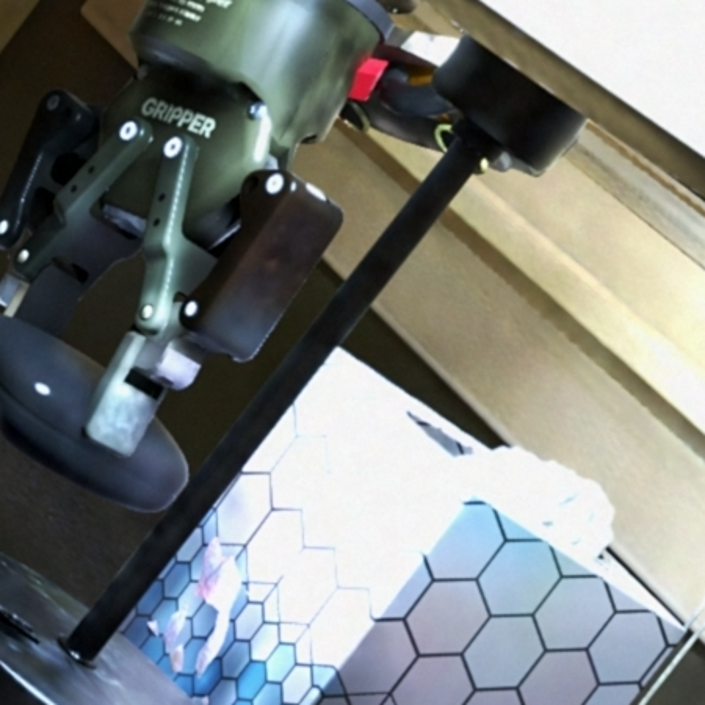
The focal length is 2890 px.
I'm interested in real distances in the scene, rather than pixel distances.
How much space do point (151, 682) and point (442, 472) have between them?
119mm

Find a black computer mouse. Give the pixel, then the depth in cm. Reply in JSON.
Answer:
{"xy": [38, 383], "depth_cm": 91.5}

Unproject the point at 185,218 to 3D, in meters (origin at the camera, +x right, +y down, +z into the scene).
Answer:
(-0.054, -0.043, 0.936)

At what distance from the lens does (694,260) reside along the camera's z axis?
1.337m

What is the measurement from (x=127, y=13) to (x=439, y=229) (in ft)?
1.367

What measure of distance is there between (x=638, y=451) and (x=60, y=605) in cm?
40.8

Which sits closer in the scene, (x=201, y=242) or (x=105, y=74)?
(x=201, y=242)

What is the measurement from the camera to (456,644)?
916 mm

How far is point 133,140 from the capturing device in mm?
955

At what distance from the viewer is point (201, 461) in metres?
1.470

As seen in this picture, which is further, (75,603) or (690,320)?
(690,320)

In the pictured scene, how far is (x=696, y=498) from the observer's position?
116.8 cm

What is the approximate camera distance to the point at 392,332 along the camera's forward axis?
4.607ft

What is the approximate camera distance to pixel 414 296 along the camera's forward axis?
1.379m

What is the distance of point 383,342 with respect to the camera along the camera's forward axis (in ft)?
4.613

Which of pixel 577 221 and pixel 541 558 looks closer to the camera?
pixel 541 558

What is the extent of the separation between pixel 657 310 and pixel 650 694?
27.8cm

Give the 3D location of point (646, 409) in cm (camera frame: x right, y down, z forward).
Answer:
(12.4, 2.4, 121.8)
